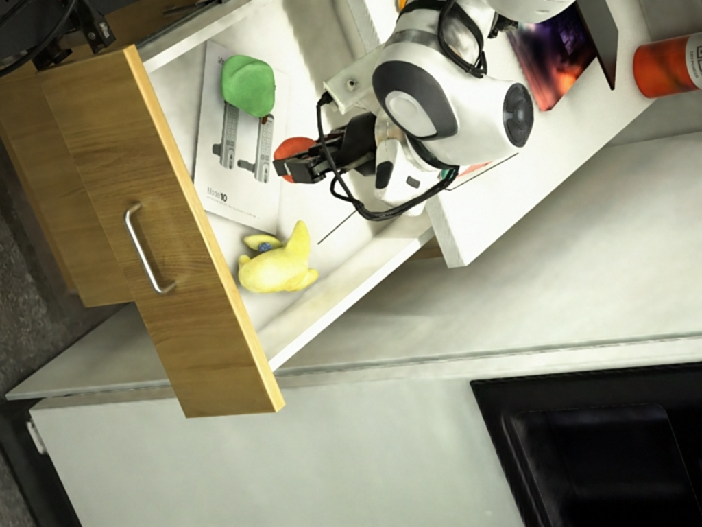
> What's the depth to the yellow toy near (282, 272), in cm? Tell me briefly.
221 cm from the camera.
> Planning a pinch grasp: is the green toy near (243, 73) narrower than the 4 cm finger gap?
no
> closest to cam between the green toy near (243, 73) and the fire extinguisher? Tell me briefly.
The green toy is nearer the lens.
